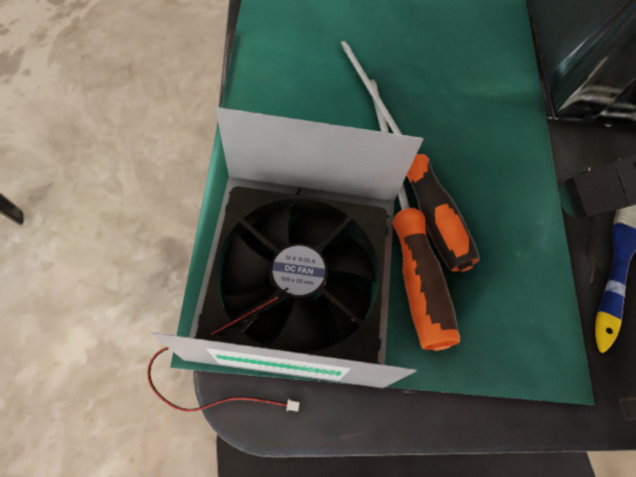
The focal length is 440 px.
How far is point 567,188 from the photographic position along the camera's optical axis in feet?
0.936

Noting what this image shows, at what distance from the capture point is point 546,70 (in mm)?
448

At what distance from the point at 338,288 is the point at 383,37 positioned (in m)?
0.281

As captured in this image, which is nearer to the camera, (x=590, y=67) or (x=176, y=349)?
(x=176, y=349)

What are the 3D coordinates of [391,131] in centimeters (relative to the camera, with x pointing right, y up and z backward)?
(6.7, 9.8, -40.3)

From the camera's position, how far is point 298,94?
0.413 metres

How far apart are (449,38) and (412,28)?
0.040m

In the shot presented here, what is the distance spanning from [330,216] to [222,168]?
104 millimetres

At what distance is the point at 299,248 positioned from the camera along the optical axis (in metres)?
0.318

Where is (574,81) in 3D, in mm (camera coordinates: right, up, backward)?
(232, 141, -398)

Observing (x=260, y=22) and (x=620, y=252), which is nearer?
(x=620, y=252)

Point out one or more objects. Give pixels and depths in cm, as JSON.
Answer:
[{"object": "orange brown handled screwdriver", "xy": [417, 269], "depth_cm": 32.0}, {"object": "grey metal cover", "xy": [273, 146], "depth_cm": 32.2}, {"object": "blue handled brush", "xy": [608, 307], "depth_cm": 34.1}]

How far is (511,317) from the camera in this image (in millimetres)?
337

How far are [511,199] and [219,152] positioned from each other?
0.256m

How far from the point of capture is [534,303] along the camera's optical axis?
343mm

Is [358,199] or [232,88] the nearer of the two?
[358,199]

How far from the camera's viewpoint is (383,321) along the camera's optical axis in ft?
1.070

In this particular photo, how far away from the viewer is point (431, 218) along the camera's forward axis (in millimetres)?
345
